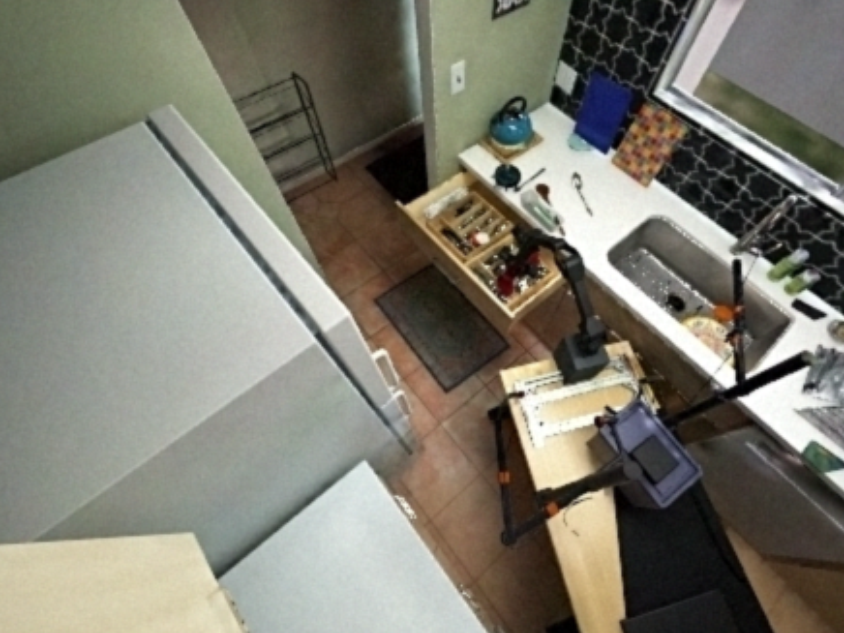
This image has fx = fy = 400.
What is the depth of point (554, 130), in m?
2.087
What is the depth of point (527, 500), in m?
2.115
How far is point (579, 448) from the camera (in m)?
1.552
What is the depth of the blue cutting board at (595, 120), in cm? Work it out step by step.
True span ≈ 30.2 cm
Endpoints: (586, 142), (613, 83)
Span in the image = sqrt((613 - 586)^2 + (142 - 83)^2) = 65 px
Depth = focal length * true span / span in the image = 400 * 30.2 / 65 = 185.8 cm
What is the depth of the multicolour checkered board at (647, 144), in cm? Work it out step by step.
True span ≈ 21.9 cm
Endpoints: (628, 131), (667, 157)
Span in the image = sqrt((667 - 628)^2 + (157 - 131)^2) = 47 px
Depth = focal length * true span / span in the image = 400 * 21.9 / 47 = 186.4 cm
